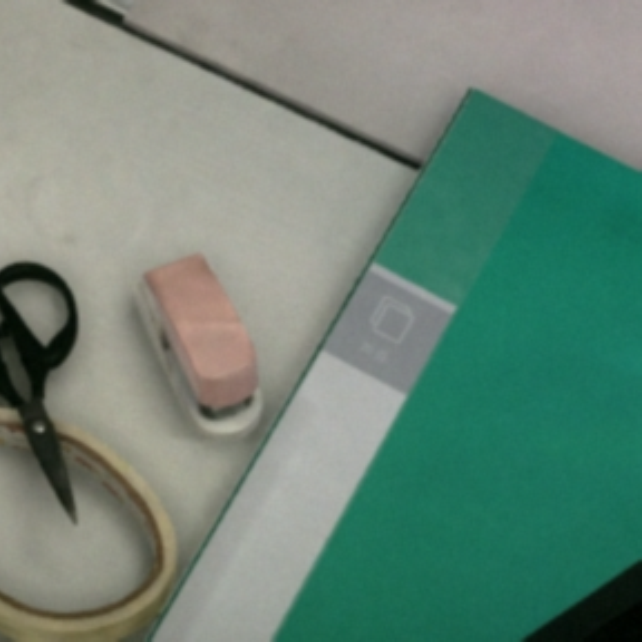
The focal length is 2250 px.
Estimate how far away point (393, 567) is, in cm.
76.8
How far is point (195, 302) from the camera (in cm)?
80.2
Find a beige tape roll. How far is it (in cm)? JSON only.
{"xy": [150, 600], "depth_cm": 76.7}
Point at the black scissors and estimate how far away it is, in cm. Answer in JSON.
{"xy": [41, 440], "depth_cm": 78.6}
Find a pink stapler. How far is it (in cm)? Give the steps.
Position in the image: (190, 317)
Edge pixels: (166, 265), (245, 436)
Apparent size = √((245 − 166)² + (436 − 265)²) = 188 px
Actual size ≈ 6.8 cm
Distance from the camera = focal length × actual size ÷ apparent size = 2250 × 6.8 ÷ 188 = 81.4 cm
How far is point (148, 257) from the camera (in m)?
0.849
